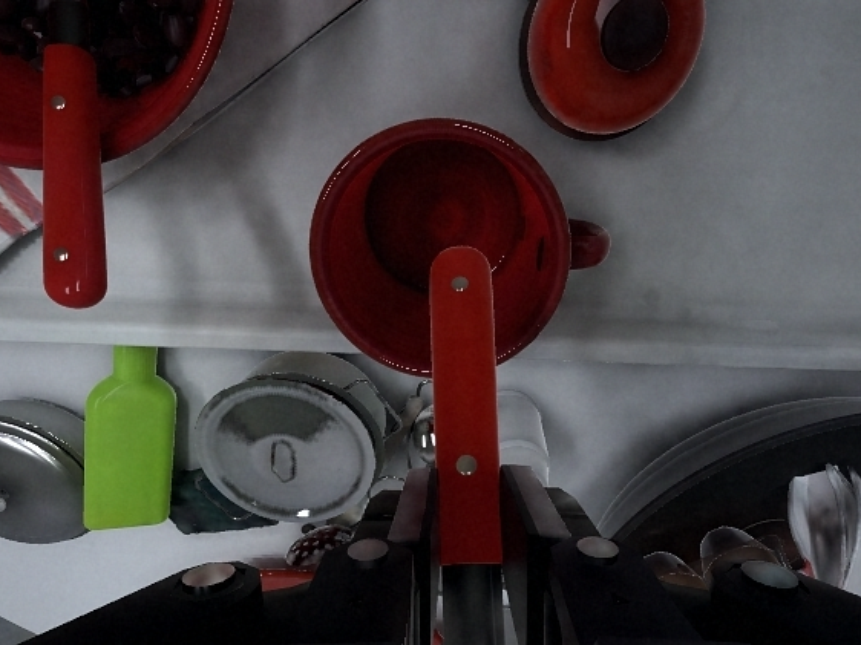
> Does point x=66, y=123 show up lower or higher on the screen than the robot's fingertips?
higher
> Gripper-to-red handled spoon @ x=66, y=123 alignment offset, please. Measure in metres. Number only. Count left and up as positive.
(0.129, 0.106)
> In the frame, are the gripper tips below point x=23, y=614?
no
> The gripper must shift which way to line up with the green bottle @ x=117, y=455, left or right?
left
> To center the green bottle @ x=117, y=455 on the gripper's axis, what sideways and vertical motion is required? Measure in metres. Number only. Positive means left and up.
(0.190, -0.033)
